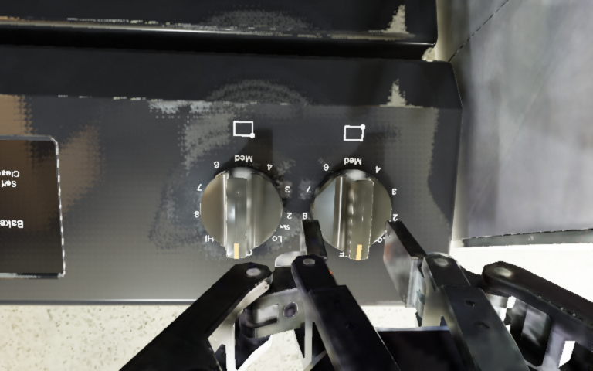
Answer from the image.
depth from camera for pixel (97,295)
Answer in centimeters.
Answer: 25.1 cm
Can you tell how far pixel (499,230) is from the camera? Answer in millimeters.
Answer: 220 mm
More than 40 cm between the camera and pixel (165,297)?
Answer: no
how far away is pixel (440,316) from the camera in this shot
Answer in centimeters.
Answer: 10.2 cm
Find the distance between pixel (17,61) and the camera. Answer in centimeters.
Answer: 24.1 cm
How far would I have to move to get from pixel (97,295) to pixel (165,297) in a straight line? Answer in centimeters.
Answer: 4.5 cm
